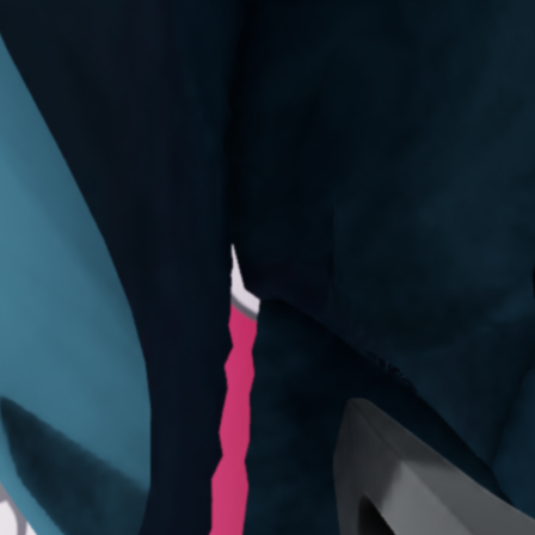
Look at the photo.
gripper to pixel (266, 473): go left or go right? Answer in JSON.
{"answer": "right"}
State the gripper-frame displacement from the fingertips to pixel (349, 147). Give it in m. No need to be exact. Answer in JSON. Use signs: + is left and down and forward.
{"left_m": -0.05, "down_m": 0.00, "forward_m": 0.11}
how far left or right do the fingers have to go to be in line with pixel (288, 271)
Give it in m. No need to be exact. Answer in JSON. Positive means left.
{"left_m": -0.04}
